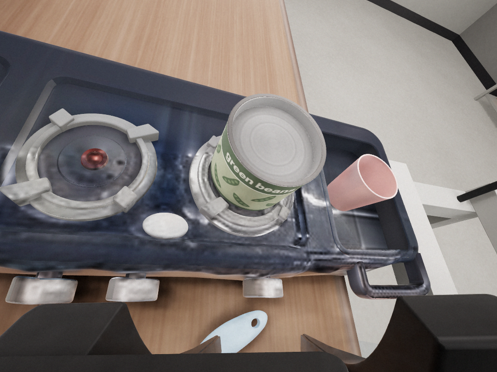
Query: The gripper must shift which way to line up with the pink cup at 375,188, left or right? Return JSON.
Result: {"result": "right"}
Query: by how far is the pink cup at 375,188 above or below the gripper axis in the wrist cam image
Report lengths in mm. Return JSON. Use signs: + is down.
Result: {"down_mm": -51}
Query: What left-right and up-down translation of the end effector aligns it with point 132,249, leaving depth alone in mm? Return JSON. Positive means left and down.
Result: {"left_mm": 74, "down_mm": -49}
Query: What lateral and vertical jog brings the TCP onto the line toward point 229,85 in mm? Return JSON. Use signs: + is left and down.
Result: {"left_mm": 33, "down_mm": -153}
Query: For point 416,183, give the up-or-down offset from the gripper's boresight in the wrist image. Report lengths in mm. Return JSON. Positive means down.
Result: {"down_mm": -2}
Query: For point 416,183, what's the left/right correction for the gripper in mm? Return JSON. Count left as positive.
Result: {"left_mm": -273}
